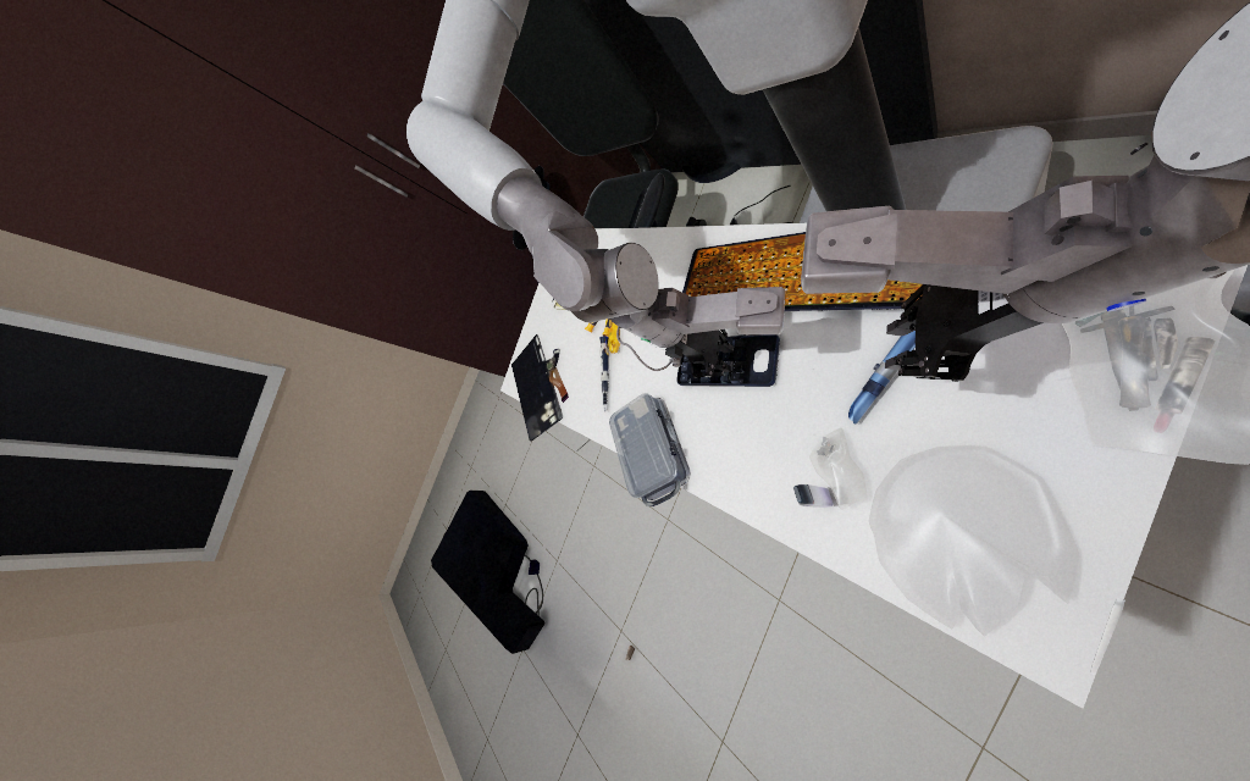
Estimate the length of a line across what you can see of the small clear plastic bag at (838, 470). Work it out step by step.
Physical span ≈ 8.5 cm
Edge pixels: (822, 436), (853, 503)
Apparent span = sqrt((853 - 822)^2 + (503 - 436)^2) = 74 px
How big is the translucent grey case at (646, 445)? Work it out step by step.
Physical span ≈ 17.7 cm
Edge pixels: (630, 401), (666, 500)
Apparent span = sqrt((666 - 630)^2 + (500 - 401)^2) = 105 px
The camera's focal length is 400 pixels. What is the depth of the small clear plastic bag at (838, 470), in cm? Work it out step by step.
Distance from the camera = focal length * physical span / apparent span = 400 * 8.5 / 74 = 45.9 cm
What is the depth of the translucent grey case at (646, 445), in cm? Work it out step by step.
Distance from the camera = focal length * physical span / apparent span = 400 * 17.7 / 105 = 67.4 cm
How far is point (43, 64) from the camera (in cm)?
85.3
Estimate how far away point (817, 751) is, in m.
1.06
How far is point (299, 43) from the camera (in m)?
1.06
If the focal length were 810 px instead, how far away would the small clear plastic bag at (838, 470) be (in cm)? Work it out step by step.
Distance from the camera = focal length * physical span / apparent span = 810 * 8.5 / 74 = 93.0 cm
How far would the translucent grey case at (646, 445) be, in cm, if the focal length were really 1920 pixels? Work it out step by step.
Distance from the camera = focal length * physical span / apparent span = 1920 * 17.7 / 105 = 323.7 cm
